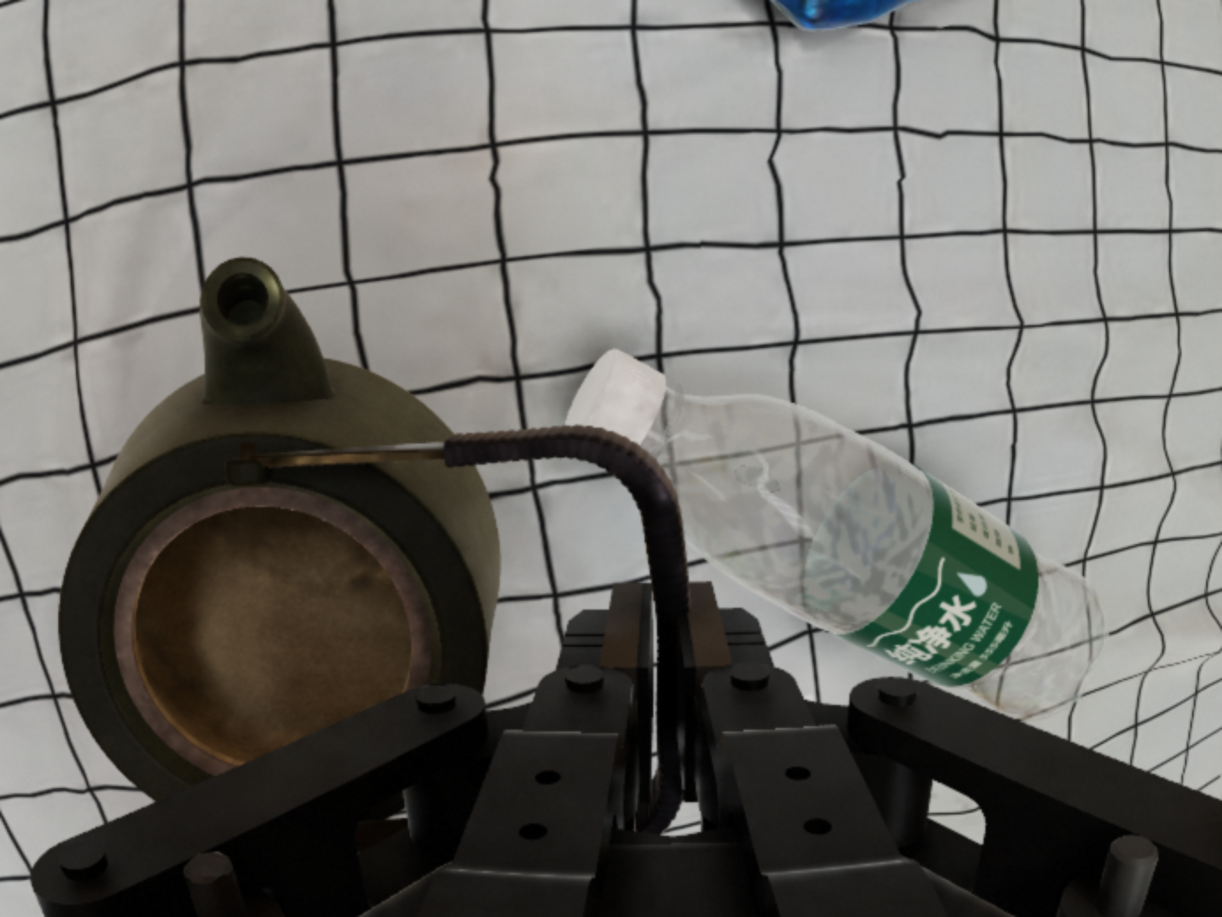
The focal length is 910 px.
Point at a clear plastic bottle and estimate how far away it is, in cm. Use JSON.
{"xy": [841, 545], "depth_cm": 26.3}
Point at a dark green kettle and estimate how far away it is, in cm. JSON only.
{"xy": [311, 606], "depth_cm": 19.9}
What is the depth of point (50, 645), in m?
0.256
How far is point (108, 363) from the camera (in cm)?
23.8
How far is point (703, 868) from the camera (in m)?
0.078
